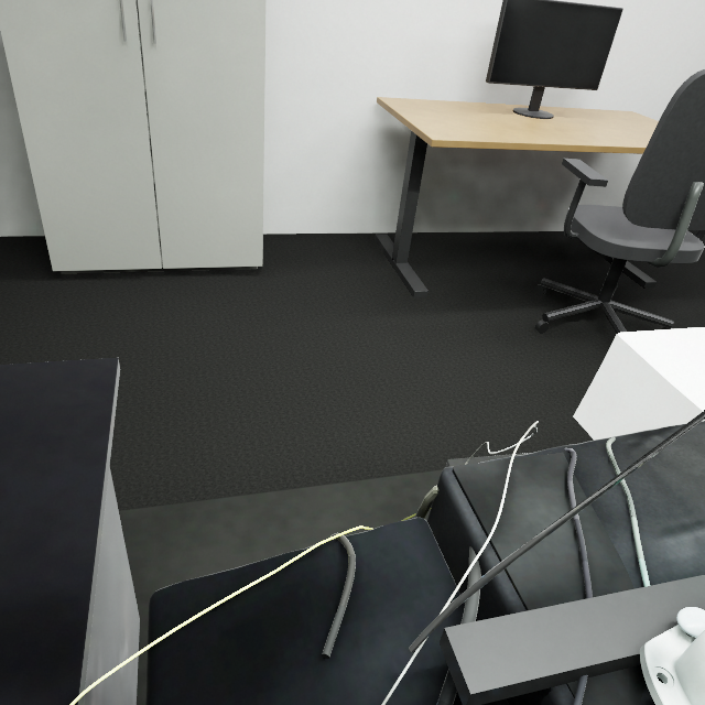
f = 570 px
Prompt: how far away is the grey cable seen at (340, 608) from the camera in this shot
Response: The camera is 57 centimetres from the grey cable seen at (340, 608).

Prompt: Tell me the distance from the camera to pixel (153, 517).
Response: The depth is 152 centimetres.

Prompt: Are the camera and pixel (314, 347) separated by more than 500 centimetres? Answer yes or no.
Response: no

Prompt: By what amount is pixel (521, 391) deeper than pixel (578, 546)?
Response: Depth difference is 155 centimetres.

